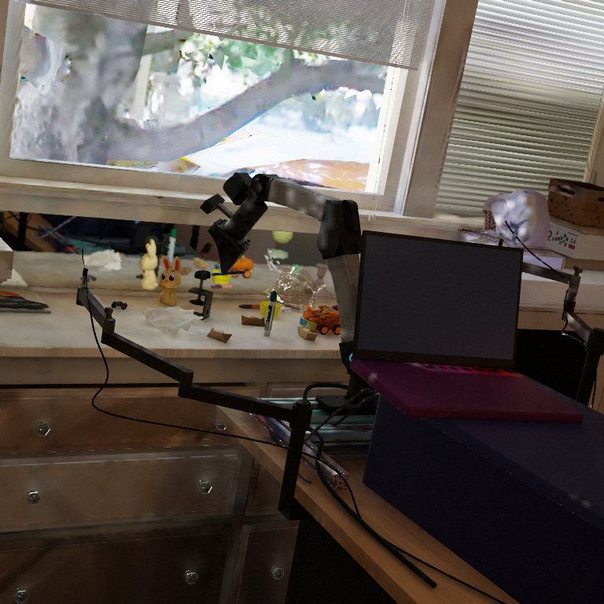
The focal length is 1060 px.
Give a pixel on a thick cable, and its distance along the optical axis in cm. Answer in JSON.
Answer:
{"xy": [318, 469], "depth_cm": 205.9}

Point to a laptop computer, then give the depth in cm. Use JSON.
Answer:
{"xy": [462, 361], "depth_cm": 215.4}

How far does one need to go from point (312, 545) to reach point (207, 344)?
0.58 meters

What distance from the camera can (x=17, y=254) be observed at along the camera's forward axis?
2711 millimetres

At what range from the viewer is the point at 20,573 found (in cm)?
248.3

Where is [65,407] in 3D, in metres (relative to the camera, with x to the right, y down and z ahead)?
(-0.532, 0.238, 2.383)

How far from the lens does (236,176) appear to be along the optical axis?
2594 millimetres

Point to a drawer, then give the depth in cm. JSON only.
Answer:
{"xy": [101, 502], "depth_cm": 253.7}

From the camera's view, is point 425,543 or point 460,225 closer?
point 425,543

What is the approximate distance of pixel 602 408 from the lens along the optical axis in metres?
3.30

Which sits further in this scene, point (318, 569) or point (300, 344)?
point (300, 344)

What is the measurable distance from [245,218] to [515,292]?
715 millimetres

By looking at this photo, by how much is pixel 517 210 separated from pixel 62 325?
1.39 m

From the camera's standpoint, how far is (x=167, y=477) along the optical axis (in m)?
2.60

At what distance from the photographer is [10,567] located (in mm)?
2466

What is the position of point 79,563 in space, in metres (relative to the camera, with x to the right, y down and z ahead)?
(-0.537, 0.630, 2.550)

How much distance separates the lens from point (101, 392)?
2.42m

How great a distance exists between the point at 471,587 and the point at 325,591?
533mm

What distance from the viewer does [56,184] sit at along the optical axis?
270.1cm

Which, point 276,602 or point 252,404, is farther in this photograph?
point 276,602
